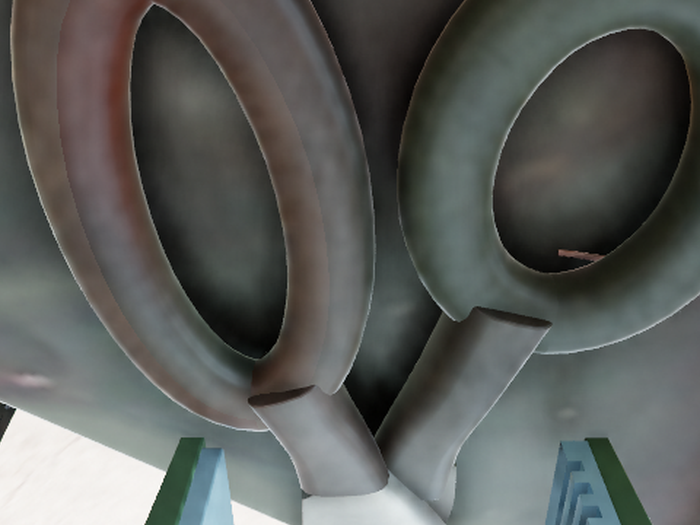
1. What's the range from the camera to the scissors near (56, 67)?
6.2 cm.
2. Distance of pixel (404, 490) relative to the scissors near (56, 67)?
7.8 cm.
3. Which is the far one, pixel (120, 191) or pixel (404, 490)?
Pixel (404, 490).
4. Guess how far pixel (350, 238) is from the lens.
7.3 cm.
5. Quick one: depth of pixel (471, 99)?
6.3 cm.
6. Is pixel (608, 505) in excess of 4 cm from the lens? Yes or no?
Yes.
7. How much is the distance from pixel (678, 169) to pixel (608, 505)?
4.5 cm.
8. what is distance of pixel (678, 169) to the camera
7.3 cm.
